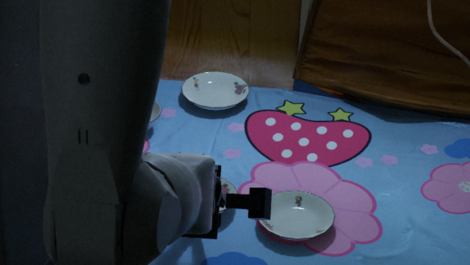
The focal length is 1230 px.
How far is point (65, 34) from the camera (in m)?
1.030
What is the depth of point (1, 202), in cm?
130.9
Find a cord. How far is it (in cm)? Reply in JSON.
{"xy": [430, 24], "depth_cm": 195.4}
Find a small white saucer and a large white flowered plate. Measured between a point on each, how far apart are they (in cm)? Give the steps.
Small white saucer: at (218, 88), depth: about 210.7 cm
Large white flowered plate: at (304, 218), depth: about 181.8 cm
Difference across the image: about 24.1 cm
Depth difference = 210.7 - 181.8 = 28.9 cm
Total distance = sqrt(difference across the image^2 + depth difference^2) = sqrt(24.1^2 + 28.9^2) = 37.6 cm
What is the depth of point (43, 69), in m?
1.060
